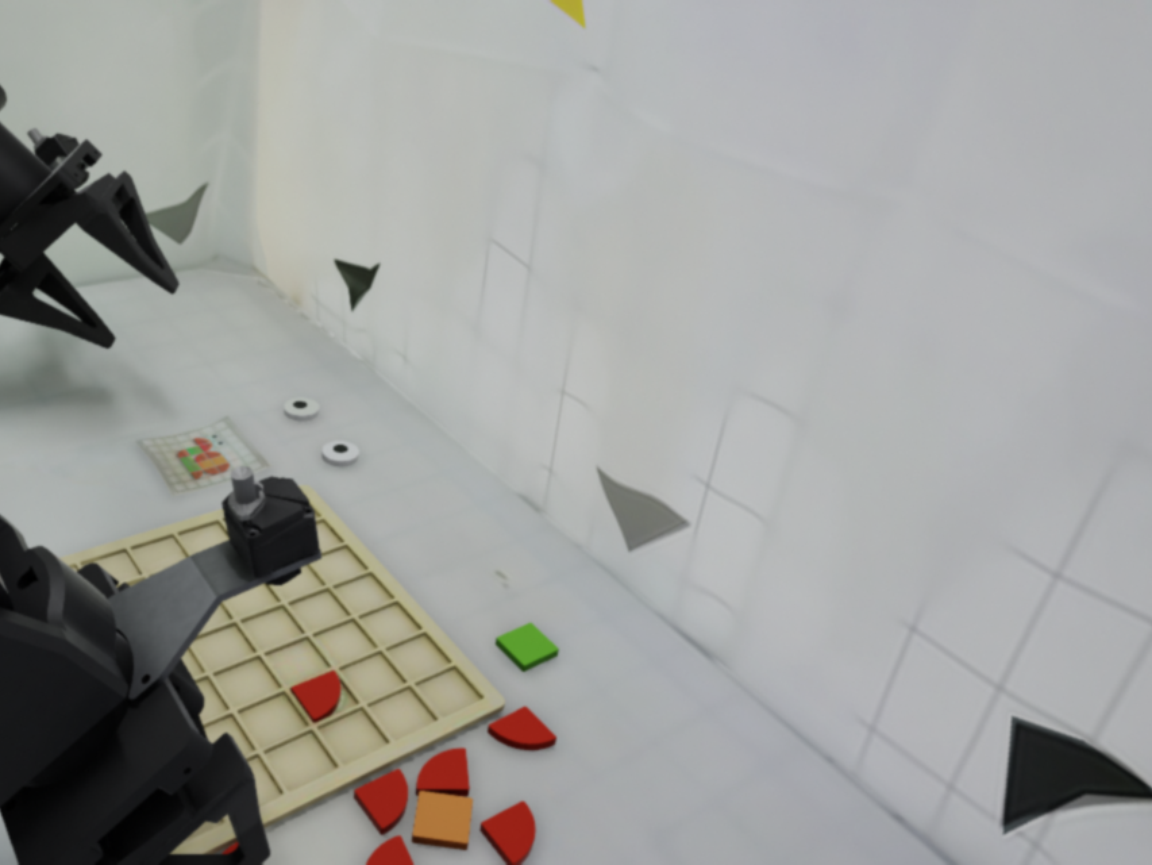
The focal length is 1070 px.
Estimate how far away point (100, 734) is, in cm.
34.1
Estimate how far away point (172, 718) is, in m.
0.340
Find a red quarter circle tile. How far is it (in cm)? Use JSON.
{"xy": [439, 772], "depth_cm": 49.7}
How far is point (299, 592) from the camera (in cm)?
59.6
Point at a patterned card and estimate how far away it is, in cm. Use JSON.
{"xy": [199, 452], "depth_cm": 70.7}
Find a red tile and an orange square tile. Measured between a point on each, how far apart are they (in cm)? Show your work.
Red tile: at (516, 829), depth ~ 47.5 cm
Orange square tile: at (451, 815), depth ~ 47.7 cm
Difference in the image plane ~ 2.9 cm
Depth difference = 47.7 - 47.5 = 0.2 cm
Total distance = sqrt(difference in the image plane**2 + depth difference**2) = sqrt(2.9**2 + 0.2**2) = 2.9 cm
